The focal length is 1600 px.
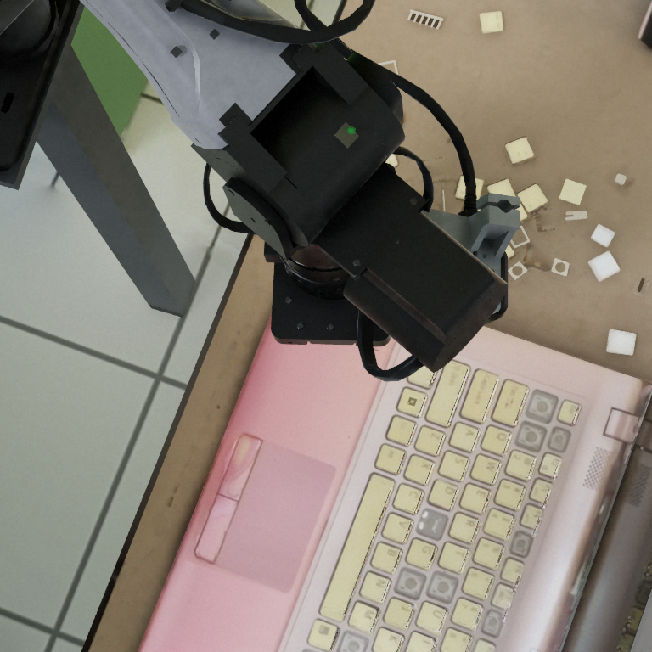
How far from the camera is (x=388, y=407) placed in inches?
39.27

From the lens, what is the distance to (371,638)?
3.165 feet

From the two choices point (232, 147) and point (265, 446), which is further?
point (265, 446)

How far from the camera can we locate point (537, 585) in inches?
37.87

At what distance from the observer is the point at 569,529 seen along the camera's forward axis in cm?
96.8

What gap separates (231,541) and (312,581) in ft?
0.185

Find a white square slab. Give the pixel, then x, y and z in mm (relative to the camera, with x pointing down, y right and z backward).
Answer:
(624,340), at (9, 189, -1015)

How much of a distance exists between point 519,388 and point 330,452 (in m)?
0.124

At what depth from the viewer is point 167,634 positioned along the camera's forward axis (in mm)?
978

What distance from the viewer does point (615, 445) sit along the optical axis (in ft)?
3.206

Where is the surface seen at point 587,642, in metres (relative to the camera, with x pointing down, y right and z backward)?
(0.170, 0.141, -0.861)

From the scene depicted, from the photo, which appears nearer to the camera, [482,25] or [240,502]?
[240,502]

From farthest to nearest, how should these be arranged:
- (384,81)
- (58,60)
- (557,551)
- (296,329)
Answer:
1. (58,60)
2. (557,551)
3. (296,329)
4. (384,81)

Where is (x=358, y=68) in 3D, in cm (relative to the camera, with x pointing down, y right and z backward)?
(-11.6, 1.5, -71.7)

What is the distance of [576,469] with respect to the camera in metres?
0.976

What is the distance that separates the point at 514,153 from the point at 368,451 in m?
0.220

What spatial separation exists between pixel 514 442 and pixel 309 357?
0.139 m

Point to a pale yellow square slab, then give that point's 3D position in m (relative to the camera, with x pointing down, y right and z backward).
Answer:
[570, 194], at (-0.085, 0.158, -1.038)

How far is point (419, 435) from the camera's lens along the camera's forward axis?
98.9cm
